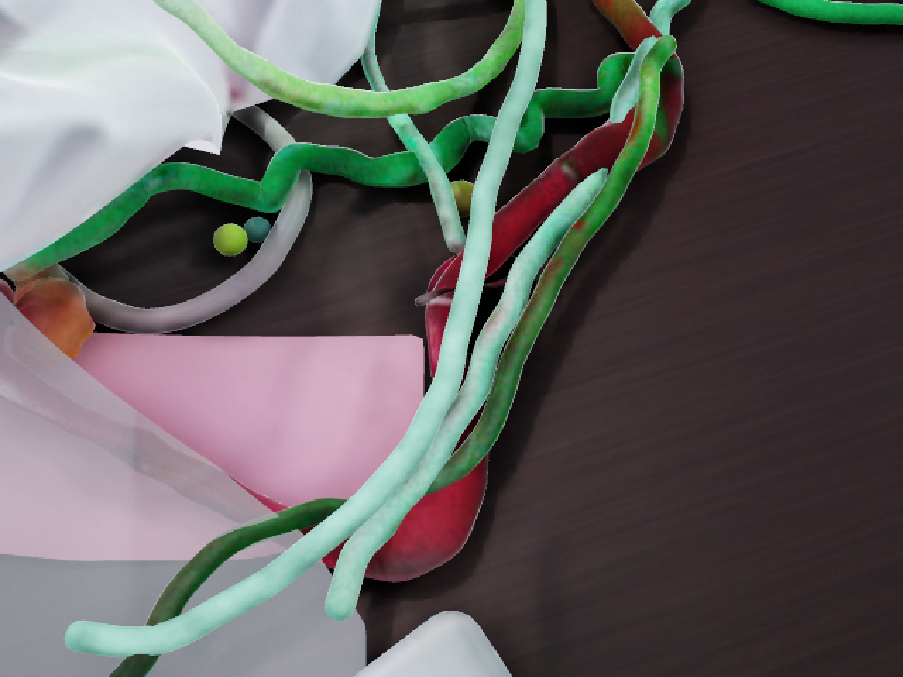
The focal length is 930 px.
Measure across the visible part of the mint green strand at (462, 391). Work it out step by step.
True size: about 13.6 cm
Edges: (328, 616), (594, 173)
Size in pixels = sqrt((594 - 328)^2 + (616 - 173)^2) = 517 px
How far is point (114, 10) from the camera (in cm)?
22.8
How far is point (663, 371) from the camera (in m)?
0.253
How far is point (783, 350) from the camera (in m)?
0.254
